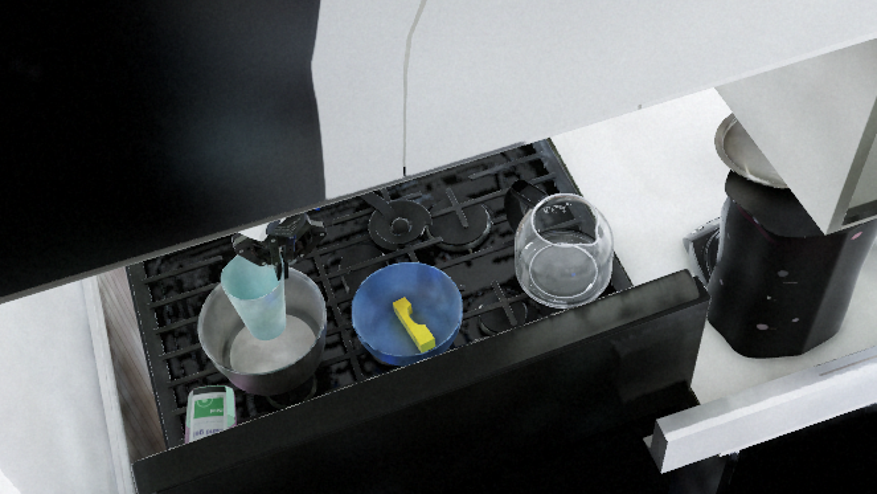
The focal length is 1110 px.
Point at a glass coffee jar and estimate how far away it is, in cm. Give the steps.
Position in the image: (546, 270)
Edge pixels: (514, 249), (612, 231)
Apparent size = √((612 - 514)² + (249 - 231)²) = 100 px
Physical size ≈ 14.7 cm
Depth = focal length × physical size / apparent size = 1110 × 14.7 / 100 = 163.2 cm
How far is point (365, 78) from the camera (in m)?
0.825
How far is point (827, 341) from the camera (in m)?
1.660
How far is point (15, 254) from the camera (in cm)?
85.6
